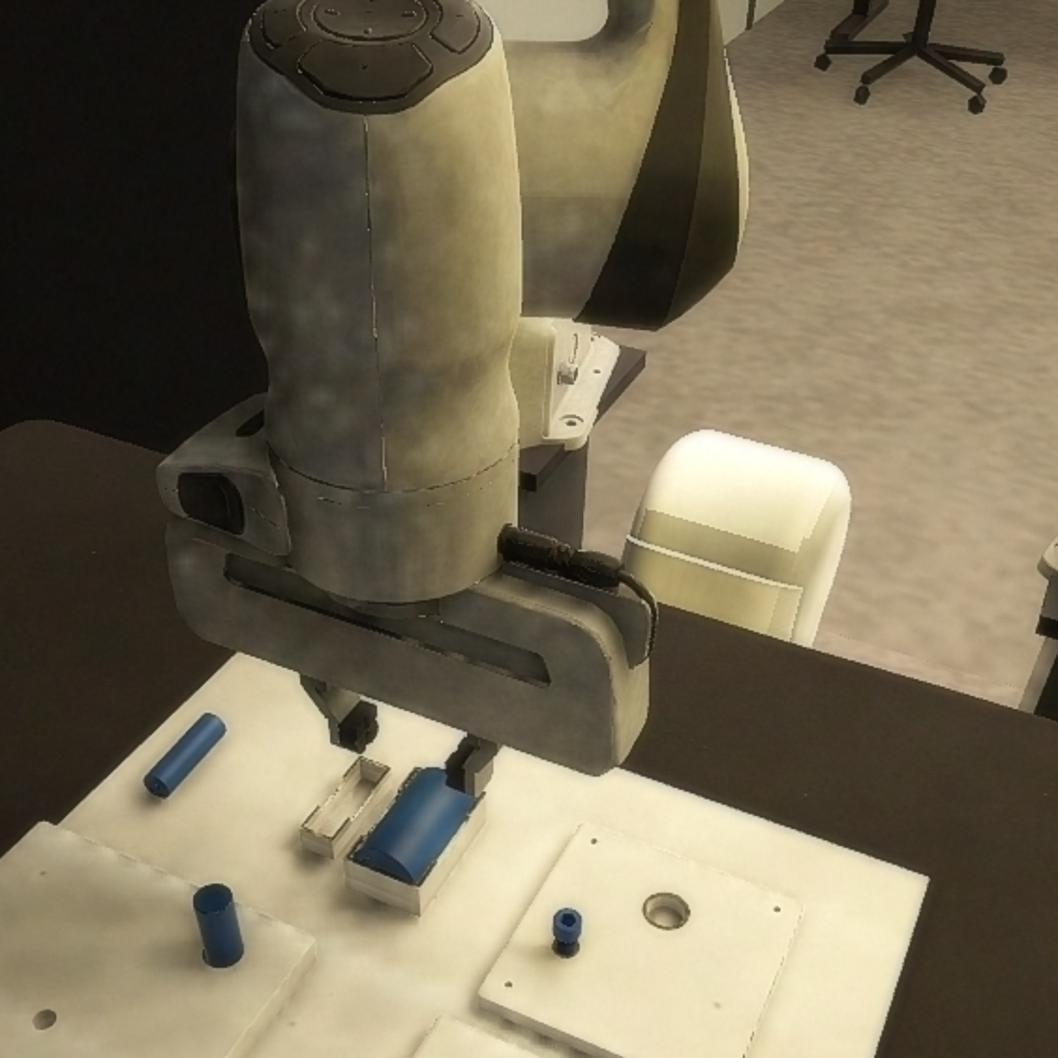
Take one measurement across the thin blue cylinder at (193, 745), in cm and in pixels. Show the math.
True span ≈ 5.1 cm
Endpoints: (150, 793), (219, 718)
Span in the image = sqrt((219 - 150)^2 + (793 - 718)^2) = 102 px
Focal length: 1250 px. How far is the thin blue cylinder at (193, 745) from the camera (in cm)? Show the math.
Distance from the camera = focal length * true span / span in the image = 1250 * 5.1 / 102 = 62.5 cm
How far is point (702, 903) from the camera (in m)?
0.563
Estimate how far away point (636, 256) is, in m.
0.438
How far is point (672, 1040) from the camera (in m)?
0.510
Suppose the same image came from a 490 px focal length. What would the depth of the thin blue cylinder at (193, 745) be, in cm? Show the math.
Distance from the camera = focal length * true span / span in the image = 490 * 5.1 / 102 = 24.5 cm
